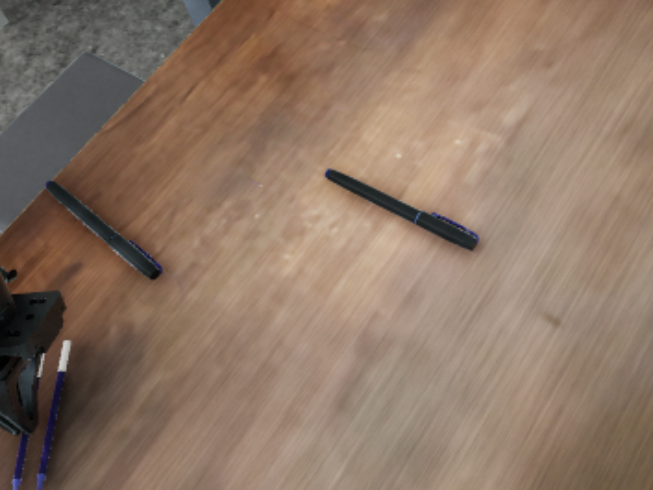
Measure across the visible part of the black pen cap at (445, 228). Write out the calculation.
True size ~ 5.5 cm
Opposite edges: (418, 215), (476, 244)
Apparent size = sqrt((476 - 418)**2 + (244 - 215)**2) = 65 px
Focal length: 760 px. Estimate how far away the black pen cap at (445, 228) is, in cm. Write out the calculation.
Depth = focal length * true size / apparent size = 760 * 5.5 / 65 = 64.3 cm
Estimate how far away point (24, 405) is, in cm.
57.2
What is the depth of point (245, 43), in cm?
75.6
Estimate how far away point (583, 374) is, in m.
0.578
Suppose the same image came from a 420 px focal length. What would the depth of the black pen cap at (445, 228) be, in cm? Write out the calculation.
Depth = focal length * true size / apparent size = 420 * 5.5 / 65 = 35.5 cm
